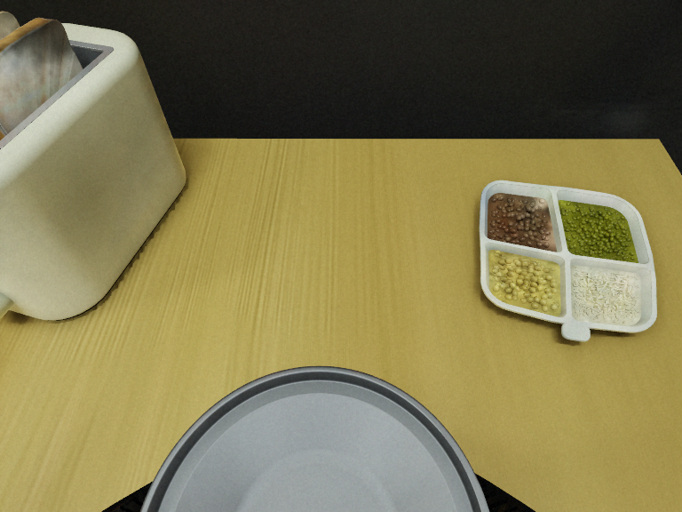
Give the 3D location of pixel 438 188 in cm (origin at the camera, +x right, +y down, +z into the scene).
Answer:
(11.3, -7.8, 51.6)

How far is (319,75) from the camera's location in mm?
599

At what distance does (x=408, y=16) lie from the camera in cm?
53.5

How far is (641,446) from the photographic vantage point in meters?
0.34

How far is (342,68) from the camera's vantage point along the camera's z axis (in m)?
0.59

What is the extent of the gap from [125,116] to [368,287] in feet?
0.89

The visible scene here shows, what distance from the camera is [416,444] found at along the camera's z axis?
0.290 feet

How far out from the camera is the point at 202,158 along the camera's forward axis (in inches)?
21.59

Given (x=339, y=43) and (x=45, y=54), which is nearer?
(x=45, y=54)

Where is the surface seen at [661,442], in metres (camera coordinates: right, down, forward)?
(0.251, 0.146, 0.347)

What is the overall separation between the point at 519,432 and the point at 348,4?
1.605 feet

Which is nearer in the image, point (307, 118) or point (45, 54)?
point (45, 54)

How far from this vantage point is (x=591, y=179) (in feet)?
1.72

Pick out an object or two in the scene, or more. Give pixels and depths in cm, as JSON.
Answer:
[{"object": "white divided tray", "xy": [534, 274], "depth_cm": 42.2}]

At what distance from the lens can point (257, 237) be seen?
0.47 meters

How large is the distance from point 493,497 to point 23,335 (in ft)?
1.45

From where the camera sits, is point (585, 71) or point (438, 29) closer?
point (438, 29)

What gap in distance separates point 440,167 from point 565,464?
1.104ft
